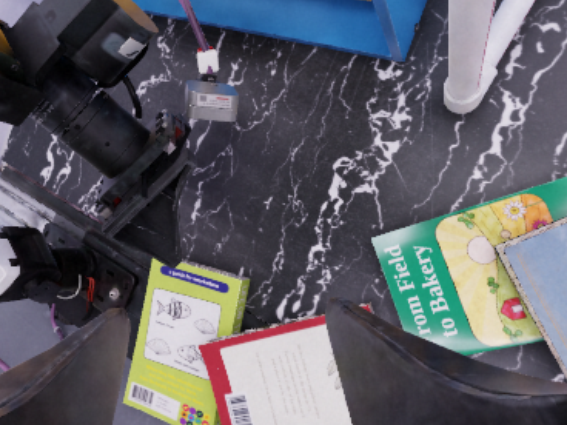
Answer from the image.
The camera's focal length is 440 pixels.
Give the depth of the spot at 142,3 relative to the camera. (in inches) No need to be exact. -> 24
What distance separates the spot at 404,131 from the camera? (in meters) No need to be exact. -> 0.48
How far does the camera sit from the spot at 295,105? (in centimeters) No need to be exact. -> 53
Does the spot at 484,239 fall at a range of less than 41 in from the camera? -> Yes.
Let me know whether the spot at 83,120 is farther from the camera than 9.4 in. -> Yes.
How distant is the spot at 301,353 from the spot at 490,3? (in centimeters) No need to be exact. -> 36
